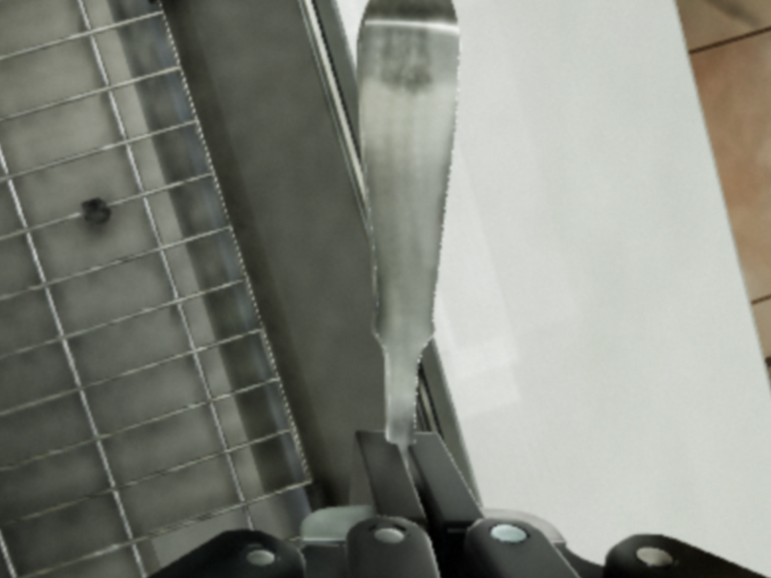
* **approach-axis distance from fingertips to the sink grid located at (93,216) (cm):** 28.5
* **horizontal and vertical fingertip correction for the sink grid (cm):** 10.1 to the left, then 0.4 up
